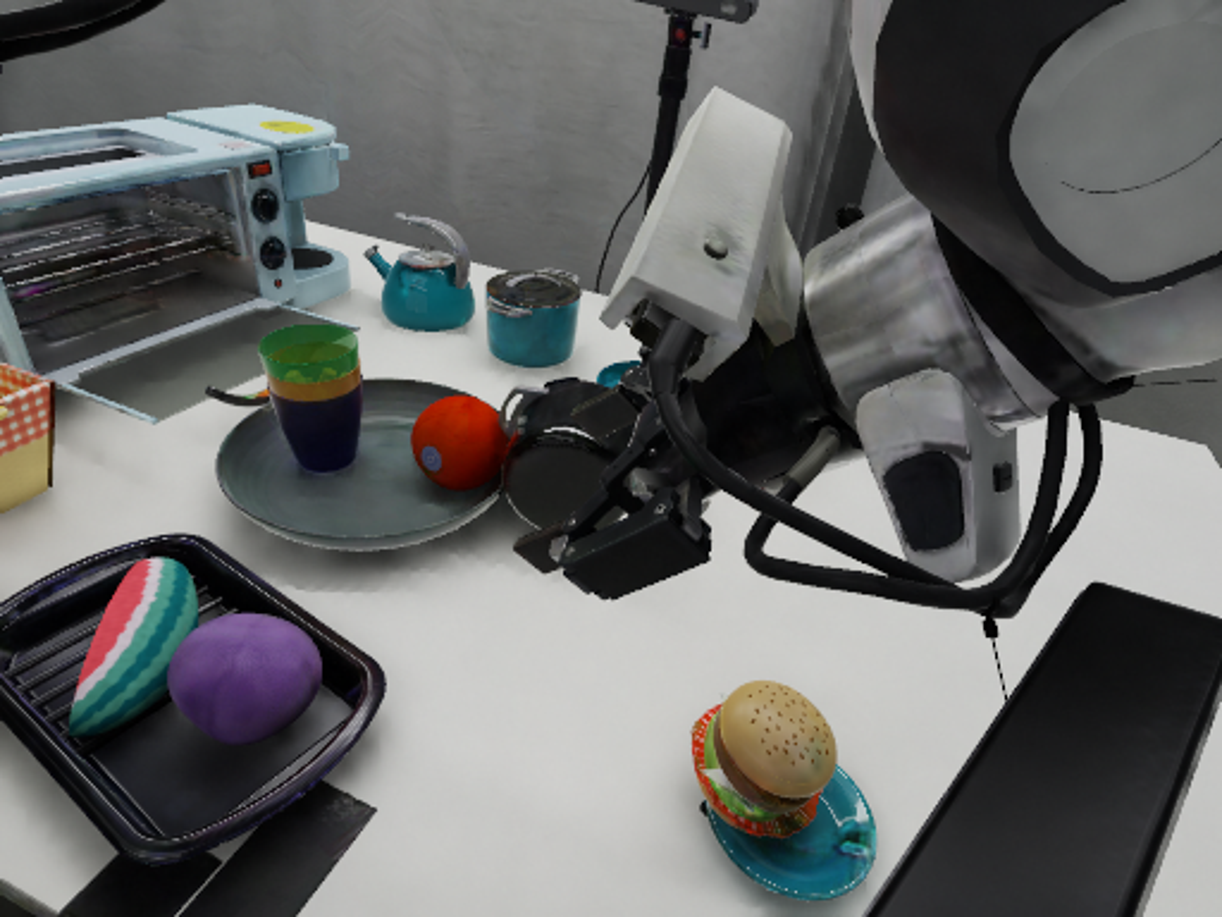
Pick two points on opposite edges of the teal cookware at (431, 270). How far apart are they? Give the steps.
Actual size ~ 11.7 cm
Edges: (382, 277), (470, 266)
Apparent size = sqrt((470 - 382)**2 + (277 - 266)**2) = 89 px
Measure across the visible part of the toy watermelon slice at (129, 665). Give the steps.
Actual size ~ 12.1 cm
Edges: (97, 735), (177, 561)
Apparent size = sqrt((177 - 97)**2 + (735 - 561)**2) = 192 px
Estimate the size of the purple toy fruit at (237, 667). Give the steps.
Actual size ~ 7.8 cm
Edges: (198, 628), (293, 723)
Apparent size = sqrt((293 - 198)**2 + (723 - 628)**2) = 134 px
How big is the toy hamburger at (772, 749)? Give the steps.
Actual size ~ 7.9 cm
Edges: (714, 809), (816, 706)
Apparent size = sqrt((816 - 714)**2 + (809 - 706)**2) = 145 px
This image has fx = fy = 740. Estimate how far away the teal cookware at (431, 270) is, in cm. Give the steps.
Depth = focal length * actual size / apparent size = 740 * 11.7 / 89 = 97.3 cm
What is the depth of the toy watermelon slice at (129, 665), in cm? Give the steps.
Depth = focal length * actual size / apparent size = 740 * 12.1 / 192 = 46.6 cm
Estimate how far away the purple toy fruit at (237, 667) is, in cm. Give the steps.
Depth = focal length * actual size / apparent size = 740 * 7.8 / 134 = 43.1 cm
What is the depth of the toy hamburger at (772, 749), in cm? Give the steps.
Depth = focal length * actual size / apparent size = 740 * 7.9 / 145 = 40.3 cm
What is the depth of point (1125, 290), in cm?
17.1
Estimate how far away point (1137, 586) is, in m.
0.652
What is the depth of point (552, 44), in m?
1.369
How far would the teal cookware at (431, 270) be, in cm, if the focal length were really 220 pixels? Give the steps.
Depth = focal length * actual size / apparent size = 220 * 11.7 / 89 = 28.9 cm
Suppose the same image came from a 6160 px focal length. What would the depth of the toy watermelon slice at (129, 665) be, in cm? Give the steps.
Depth = focal length * actual size / apparent size = 6160 * 12.1 / 192 = 388.2 cm
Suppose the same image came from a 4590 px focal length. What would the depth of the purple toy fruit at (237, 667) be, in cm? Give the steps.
Depth = focal length * actual size / apparent size = 4590 * 7.8 / 134 = 267.2 cm
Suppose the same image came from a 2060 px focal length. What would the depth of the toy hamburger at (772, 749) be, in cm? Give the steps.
Depth = focal length * actual size / apparent size = 2060 * 7.9 / 145 = 112.2 cm
